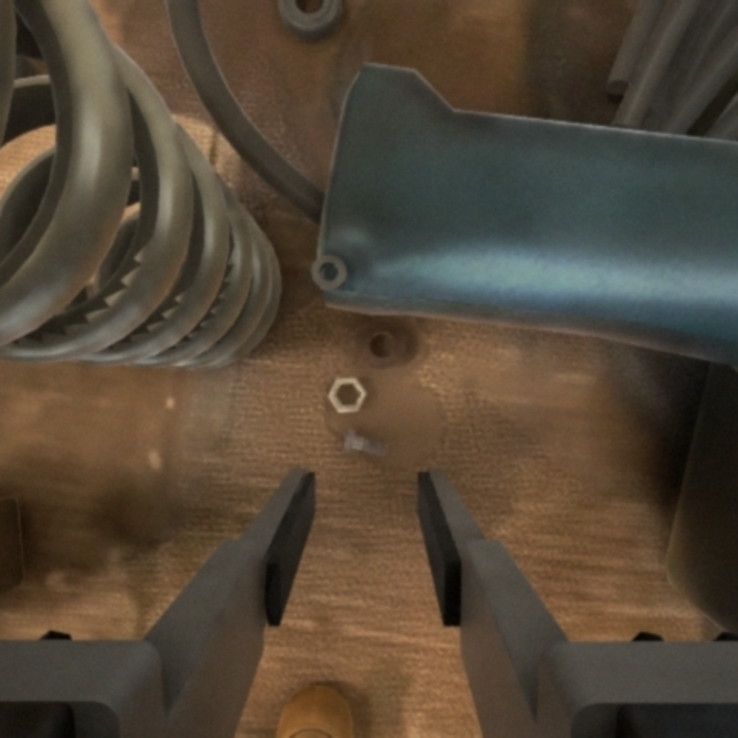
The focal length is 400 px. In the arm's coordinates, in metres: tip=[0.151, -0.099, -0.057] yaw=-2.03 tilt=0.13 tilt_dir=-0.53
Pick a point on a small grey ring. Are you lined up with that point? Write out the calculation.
Small grey ring: at (300, 29)
Where the gripper would land: (368, 462)
Gap right in the picture ≈ -0.026 m
Gap up in the picture ≈ 0.167 m
Picture right, in the arm's axes = (cos(yaw), sin(yaw)) = (cos(-2.03), sin(-2.03)) = (-0.443, -0.896)
Picture up, in the arm's axes = (-sin(yaw), cos(yaw)) = (0.896, -0.443)
Move = gap right × picture right + gap up × picture up = -0.026 × (-0.443, -0.896) + 0.167 × (0.896, -0.443) = (0.161, -0.051) m
New position = tip + move = (0.151, -0.099) + (0.161, -0.051) = (0.312, -0.150) m
Distance to move = √(0.161² + (-0.051)²) = 0.169 m
Lined up (within 0.02 m)? 0.169 ≥ 0.02, so no
